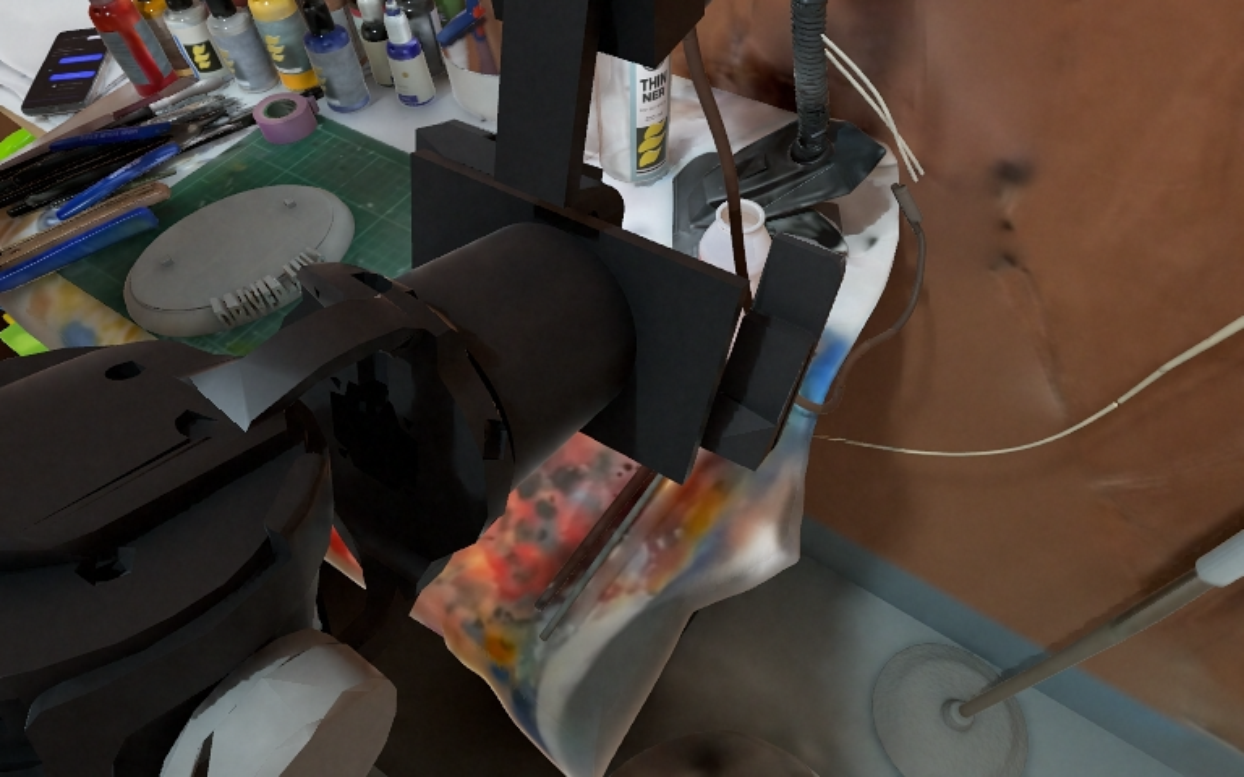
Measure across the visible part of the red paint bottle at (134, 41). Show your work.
Physical span ≈ 3.7 cm
Endpoints: (113, 56), (152, 30)
Span in pixels = √((152 - 113)² + (56 - 30)²) = 47 px
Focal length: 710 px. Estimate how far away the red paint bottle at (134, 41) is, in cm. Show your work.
Depth = focal length × physical span / span in pixels = 710 × 3.7 / 47 = 55.9 cm
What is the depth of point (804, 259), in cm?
18.5
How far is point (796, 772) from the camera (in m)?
0.78
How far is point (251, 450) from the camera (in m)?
0.10
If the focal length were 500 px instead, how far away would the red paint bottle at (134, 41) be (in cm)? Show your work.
Depth = focal length × physical span / span in pixels = 500 × 3.7 / 47 = 39.4 cm
